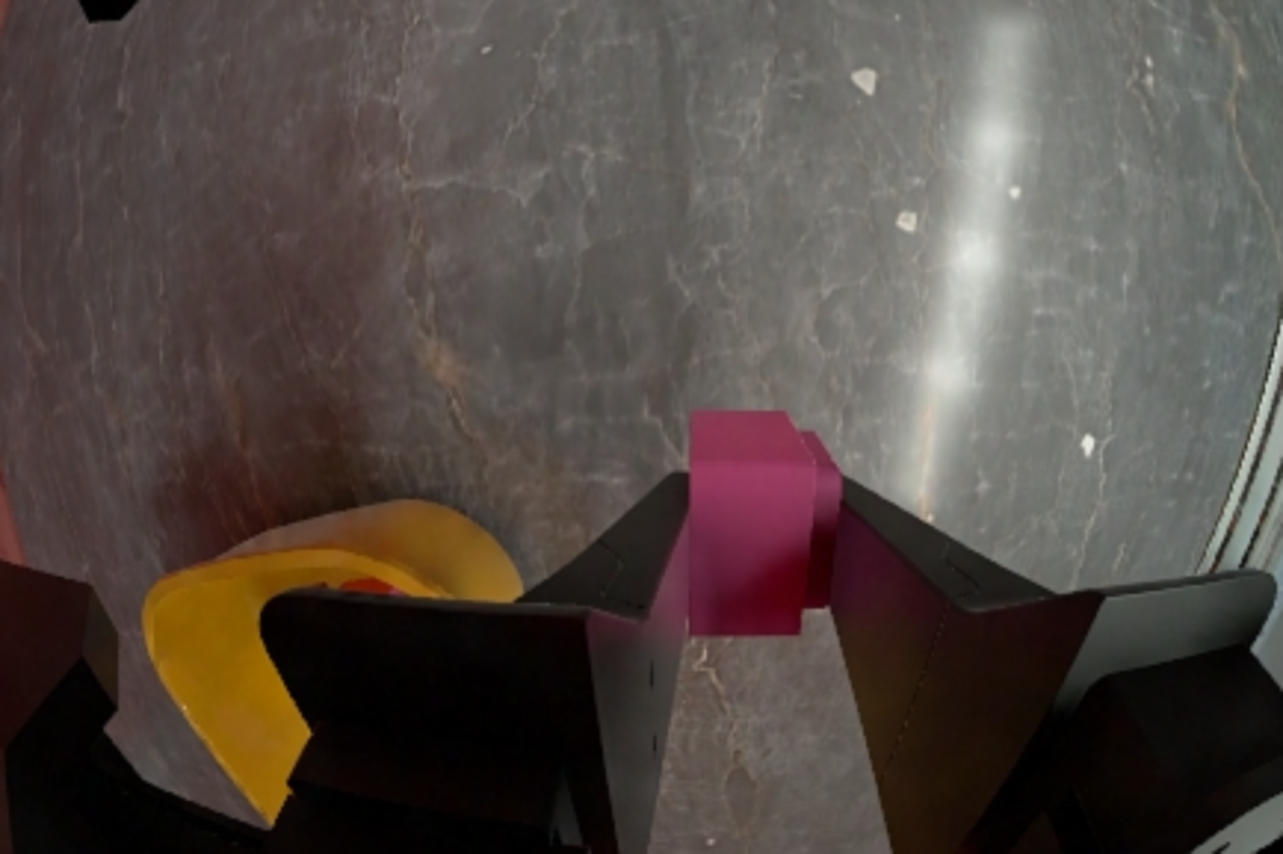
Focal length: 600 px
[request] How big is the pink toy brick @ (755, 471) along its longest side? Use centimetres. Use a full sentence.
[reply] The longest measurement of the pink toy brick @ (755, 471) is around 4.2 centimetres.
[request] Hey, how wide's the pink toy brick @ (755, 471)? Use centimetres. Use a full sentence.
[reply] In reality, the pink toy brick @ (755, 471) is 2.4 centimetres wide.
